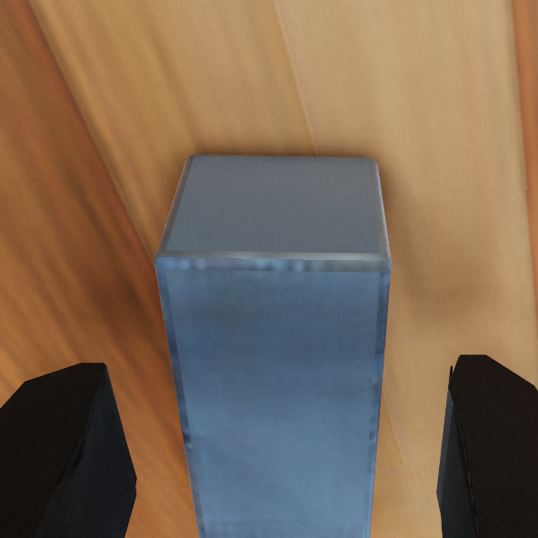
### Along the approach direction, how far must the gripper still advance to reach the spot at (183, 194)? Tell me briefly.
Looks like 1.1 cm.

### Where is the spot at (191, 502) left-right relative to the gripper fingers, and how far? Tell me briefly.
My estimate is 2.5 cm left.

### Sideways distance, fingertips to the spot at (183, 194)? Tell me briefly.
1.3 cm left, approximately.

### if the hand moves 1 cm straight ahead, does it still fall short of the spot at (191, 502)
Yes or no?
Yes

